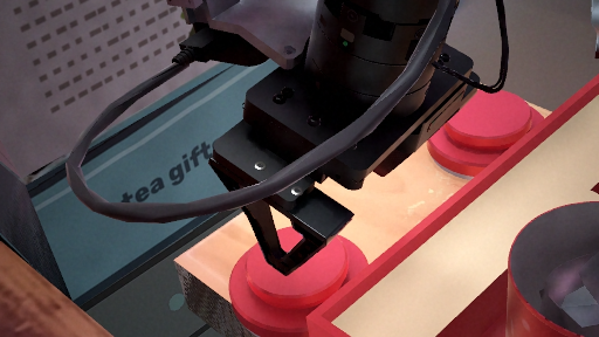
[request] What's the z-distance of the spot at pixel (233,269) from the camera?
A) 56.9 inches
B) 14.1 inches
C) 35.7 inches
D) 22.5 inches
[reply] D)
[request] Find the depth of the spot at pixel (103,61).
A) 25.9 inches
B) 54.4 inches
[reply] A)
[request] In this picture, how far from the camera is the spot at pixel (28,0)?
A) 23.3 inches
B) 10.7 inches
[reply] A)
